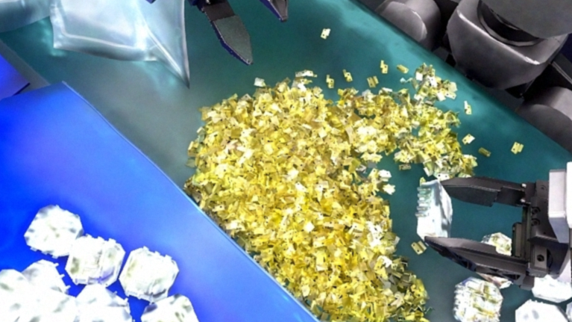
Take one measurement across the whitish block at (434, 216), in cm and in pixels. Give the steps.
Physical size ≈ 4.6 cm
Edges: (431, 181), (436, 236)
Apparent size = √((436 − 431)² + (236 − 181)²) = 55 px
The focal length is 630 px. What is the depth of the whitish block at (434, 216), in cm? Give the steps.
Distance from the camera = focal length × physical size / apparent size = 630 × 4.6 / 55 = 52.7 cm
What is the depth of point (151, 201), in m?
0.63
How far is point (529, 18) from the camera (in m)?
0.67
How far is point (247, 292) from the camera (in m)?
0.60
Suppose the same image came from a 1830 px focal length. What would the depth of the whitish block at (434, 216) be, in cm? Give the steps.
Distance from the camera = focal length × physical size / apparent size = 1830 × 4.6 / 55 = 153.1 cm
